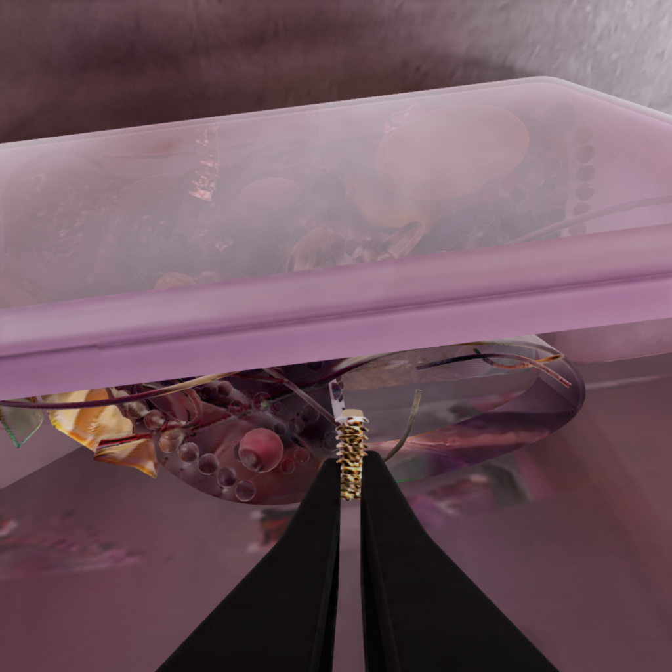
How much farther the spot at (335, 445) is than the spot at (364, 294) from the camera: 8.6 cm.
The distance from the spot at (348, 88) to the spot at (566, 16) is 5.2 cm.
From the lens, the spot at (551, 7) is about 12.4 cm away.
The depth of the spot at (411, 446) is 17.3 cm.
In camera coordinates, the spot at (599, 35) has a depth of 12.8 cm.
The spot at (566, 16) sits 12.5 cm from the camera.
